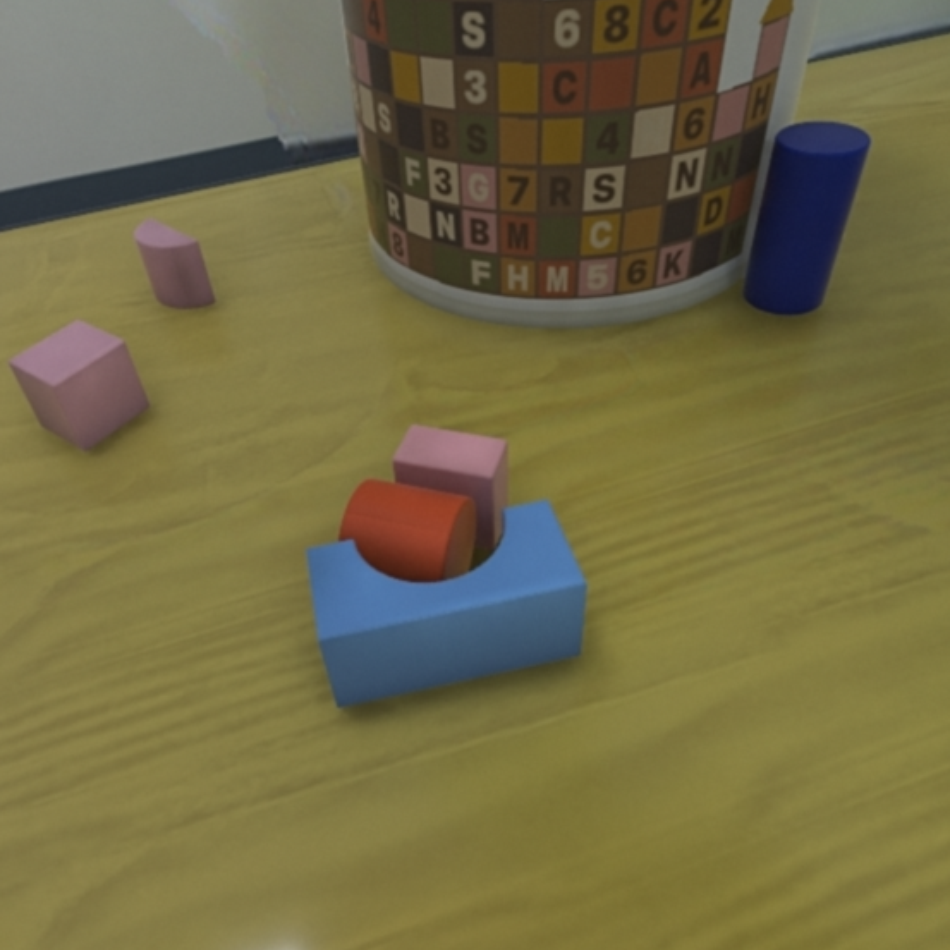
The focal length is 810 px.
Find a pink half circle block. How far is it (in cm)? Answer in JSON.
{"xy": [177, 277], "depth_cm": 32.8}
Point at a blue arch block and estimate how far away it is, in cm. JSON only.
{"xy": [392, 629], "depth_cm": 17.8}
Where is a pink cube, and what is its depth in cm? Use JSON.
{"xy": [103, 385], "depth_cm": 27.2}
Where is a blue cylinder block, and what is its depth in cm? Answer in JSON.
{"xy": [822, 194], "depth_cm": 26.0}
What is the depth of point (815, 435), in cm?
24.6
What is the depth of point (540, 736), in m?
0.18
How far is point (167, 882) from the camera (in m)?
0.17
